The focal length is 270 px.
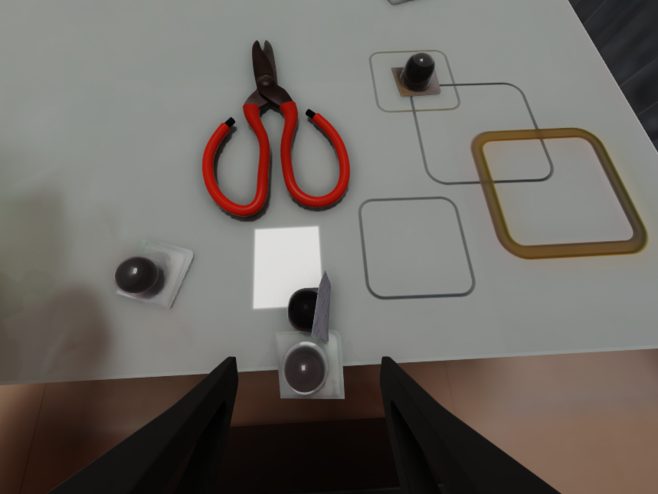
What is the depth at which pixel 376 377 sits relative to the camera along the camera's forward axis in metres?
0.553

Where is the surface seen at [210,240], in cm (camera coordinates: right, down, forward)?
(-8.3, -0.6, 17.7)

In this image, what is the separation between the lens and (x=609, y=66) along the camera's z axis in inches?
26.36

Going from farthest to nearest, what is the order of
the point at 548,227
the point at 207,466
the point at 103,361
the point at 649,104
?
1. the point at 649,104
2. the point at 548,227
3. the point at 103,361
4. the point at 207,466

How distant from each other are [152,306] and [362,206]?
154 millimetres

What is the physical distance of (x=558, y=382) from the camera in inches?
22.64

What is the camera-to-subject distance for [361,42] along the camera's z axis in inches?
9.38

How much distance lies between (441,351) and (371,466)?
0.251 m

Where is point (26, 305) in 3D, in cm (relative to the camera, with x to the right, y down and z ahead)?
(-19.2, 3.6, 15.8)

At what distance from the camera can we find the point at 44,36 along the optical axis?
0.220 m

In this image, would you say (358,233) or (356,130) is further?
(356,130)

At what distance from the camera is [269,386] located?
53.4cm

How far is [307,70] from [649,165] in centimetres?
28.1

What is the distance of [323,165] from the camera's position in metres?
0.199

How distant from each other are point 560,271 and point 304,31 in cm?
28.9

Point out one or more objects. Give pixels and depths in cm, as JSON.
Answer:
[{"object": "red handled scissors", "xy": [267, 85], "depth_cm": 20.5}]

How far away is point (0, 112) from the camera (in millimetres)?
194

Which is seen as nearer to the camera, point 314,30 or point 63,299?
point 63,299
